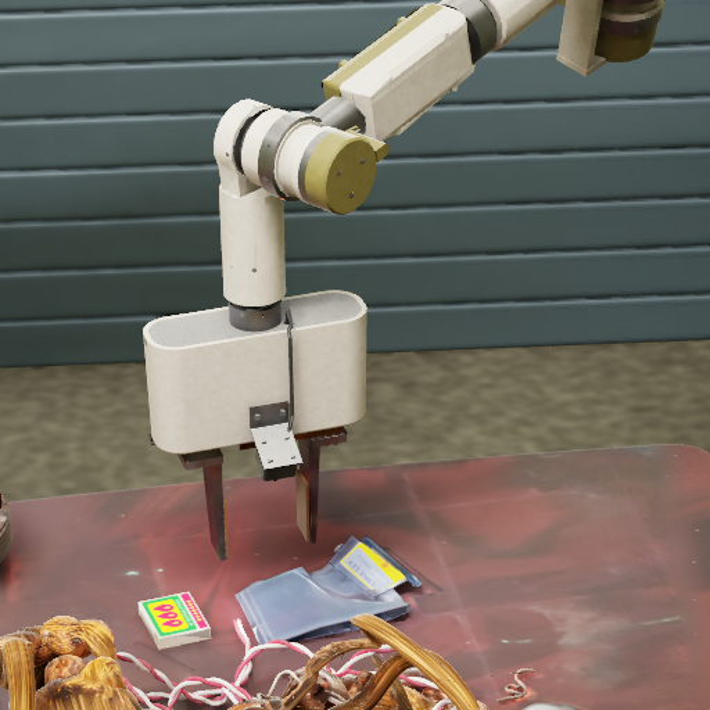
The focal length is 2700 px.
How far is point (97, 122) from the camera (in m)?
3.57
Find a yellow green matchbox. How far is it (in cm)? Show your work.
Position in the image: (164, 620)
Opposite edges: (145, 626), (202, 614)
Span in pixels = √((202 - 145)² + (626 - 614)²) = 58 px
Physical span ≈ 4.1 cm
Depth = focal length · physical span / span in pixels = 2700 · 4.1 / 58 = 190.9 cm
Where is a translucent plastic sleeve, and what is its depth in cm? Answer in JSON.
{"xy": [297, 598], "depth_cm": 192.2}
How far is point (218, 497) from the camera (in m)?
1.86
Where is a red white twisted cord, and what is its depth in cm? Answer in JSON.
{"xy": [246, 669], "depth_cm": 186.1}
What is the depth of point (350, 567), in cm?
195.9
